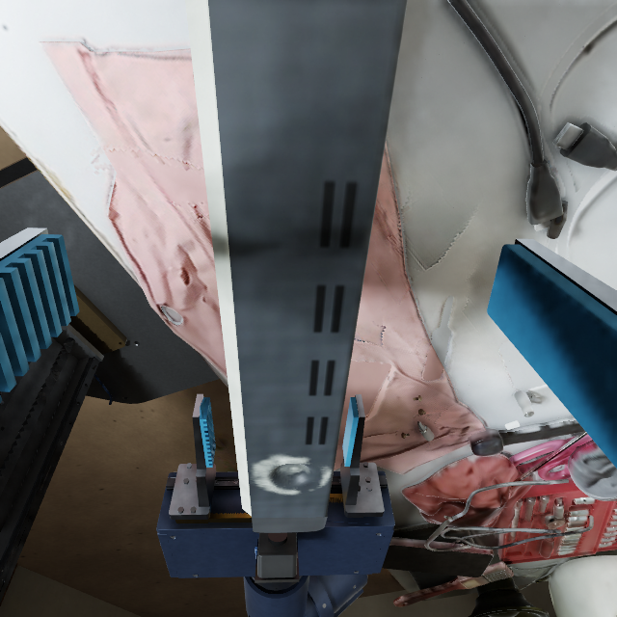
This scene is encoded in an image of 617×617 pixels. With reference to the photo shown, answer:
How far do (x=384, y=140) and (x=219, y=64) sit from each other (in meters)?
0.031

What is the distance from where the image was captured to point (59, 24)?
0.784ft

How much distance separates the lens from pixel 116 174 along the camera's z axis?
11.61 inches

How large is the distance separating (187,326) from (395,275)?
0.176m

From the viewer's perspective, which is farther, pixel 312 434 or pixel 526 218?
pixel 526 218

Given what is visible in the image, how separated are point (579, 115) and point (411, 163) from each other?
10.4cm

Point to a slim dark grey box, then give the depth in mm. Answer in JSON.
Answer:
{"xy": [312, 132], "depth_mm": 81}

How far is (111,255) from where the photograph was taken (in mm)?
788

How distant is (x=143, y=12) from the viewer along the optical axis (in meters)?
0.237

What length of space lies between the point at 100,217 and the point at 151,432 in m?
1.695

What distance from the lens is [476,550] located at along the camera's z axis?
25.86 inches

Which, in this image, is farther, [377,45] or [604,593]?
[604,593]

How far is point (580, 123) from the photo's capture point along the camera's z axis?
0.282 meters

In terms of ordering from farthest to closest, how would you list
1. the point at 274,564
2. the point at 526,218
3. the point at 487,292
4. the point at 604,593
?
the point at 604,593 → the point at 487,292 → the point at 526,218 → the point at 274,564

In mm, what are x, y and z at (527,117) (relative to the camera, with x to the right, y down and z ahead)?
(132, -115, 273)

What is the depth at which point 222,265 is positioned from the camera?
102 millimetres

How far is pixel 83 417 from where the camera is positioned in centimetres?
175.8

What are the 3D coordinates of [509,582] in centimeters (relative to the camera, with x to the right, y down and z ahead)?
(34.8, 47.5, 78.8)
